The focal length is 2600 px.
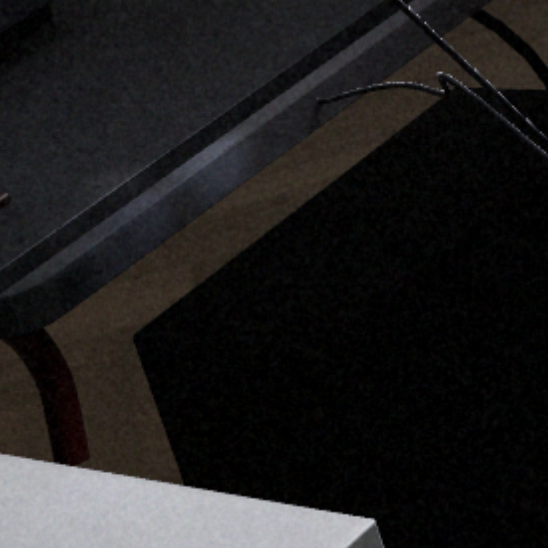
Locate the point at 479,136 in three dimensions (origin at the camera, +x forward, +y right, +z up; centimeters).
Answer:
(241.2, 19.0, 12.8)

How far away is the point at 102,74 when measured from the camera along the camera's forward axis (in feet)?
5.134

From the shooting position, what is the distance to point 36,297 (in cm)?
133.8

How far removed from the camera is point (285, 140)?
1.464m

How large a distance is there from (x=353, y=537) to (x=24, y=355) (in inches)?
14.25

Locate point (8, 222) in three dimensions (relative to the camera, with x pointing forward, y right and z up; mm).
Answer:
(1391, -141, 28)

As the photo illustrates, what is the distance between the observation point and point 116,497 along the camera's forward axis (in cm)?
122.7

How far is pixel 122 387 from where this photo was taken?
3.103 m

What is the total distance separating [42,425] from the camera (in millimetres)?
3072

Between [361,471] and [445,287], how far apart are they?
0.179 meters

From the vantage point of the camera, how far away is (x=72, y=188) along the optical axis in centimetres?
140.9

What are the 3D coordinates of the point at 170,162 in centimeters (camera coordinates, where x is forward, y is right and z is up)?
(142.0, -5.6, 6.1)

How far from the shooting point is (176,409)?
2251 mm

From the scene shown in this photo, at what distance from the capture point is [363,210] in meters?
2.336
